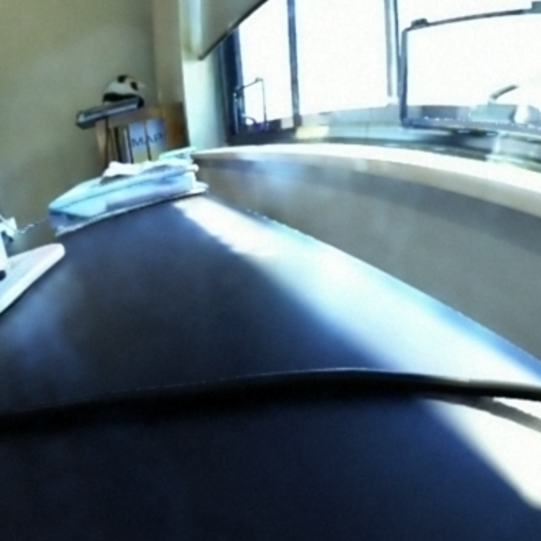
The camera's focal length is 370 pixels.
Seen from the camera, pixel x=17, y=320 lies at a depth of 0.211 metres.
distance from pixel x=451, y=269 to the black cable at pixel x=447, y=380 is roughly 0.217 metres
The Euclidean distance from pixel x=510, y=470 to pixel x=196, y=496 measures 0.084 metres.
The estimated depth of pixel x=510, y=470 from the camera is 0.072 metres.
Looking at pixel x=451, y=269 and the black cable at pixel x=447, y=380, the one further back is pixel x=451, y=269.
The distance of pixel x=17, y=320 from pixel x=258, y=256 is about 0.169 metres.
